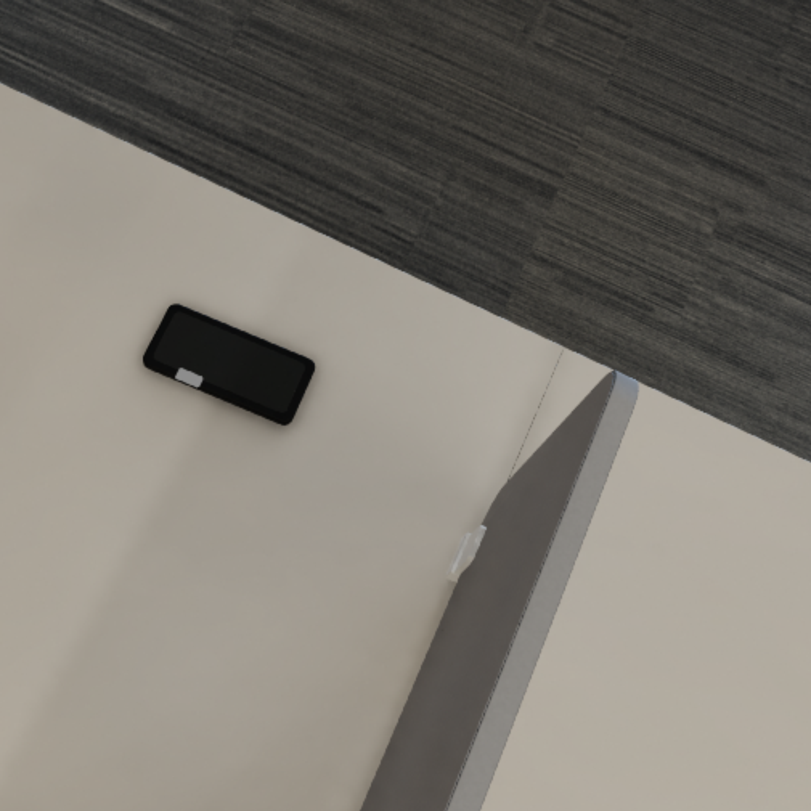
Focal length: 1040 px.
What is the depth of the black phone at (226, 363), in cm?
98.2
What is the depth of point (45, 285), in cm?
99.4
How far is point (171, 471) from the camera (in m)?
0.941
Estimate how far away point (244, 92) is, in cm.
200.9
